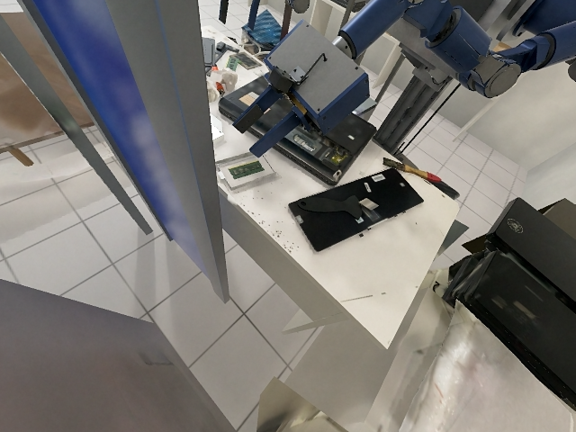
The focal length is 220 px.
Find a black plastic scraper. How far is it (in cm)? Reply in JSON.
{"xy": [328, 207], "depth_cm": 41.0}
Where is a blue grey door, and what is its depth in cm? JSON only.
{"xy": [137, 76], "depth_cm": 20.5}
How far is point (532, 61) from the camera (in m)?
0.438
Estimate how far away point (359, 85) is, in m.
0.282
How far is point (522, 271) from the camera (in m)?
0.586
